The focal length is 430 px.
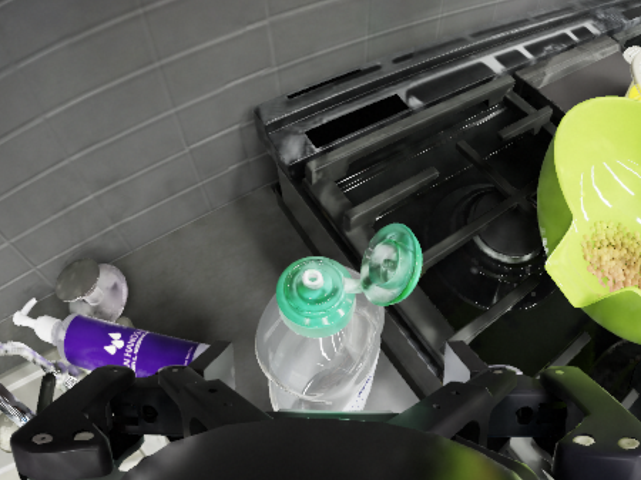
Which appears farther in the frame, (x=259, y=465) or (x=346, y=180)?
(x=346, y=180)

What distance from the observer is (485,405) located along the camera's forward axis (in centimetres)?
10.0

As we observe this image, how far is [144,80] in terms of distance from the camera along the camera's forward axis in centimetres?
29.8

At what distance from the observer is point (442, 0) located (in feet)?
1.27

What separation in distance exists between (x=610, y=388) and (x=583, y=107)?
22.3cm

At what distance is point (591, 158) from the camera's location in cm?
29.0

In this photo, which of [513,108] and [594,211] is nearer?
[594,211]

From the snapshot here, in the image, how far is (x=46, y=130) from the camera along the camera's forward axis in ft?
0.91

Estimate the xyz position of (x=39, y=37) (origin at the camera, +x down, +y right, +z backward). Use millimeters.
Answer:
(-129, -191, -224)

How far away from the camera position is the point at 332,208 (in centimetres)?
33.7

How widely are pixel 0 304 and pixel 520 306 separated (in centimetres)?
51.2

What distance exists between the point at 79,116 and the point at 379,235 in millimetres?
262

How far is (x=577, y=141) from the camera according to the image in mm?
278

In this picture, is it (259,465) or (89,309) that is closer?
(259,465)

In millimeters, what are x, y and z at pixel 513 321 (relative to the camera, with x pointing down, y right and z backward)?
(72, 163, -338)

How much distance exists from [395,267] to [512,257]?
0.23 m

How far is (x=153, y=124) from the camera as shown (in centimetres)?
33.3
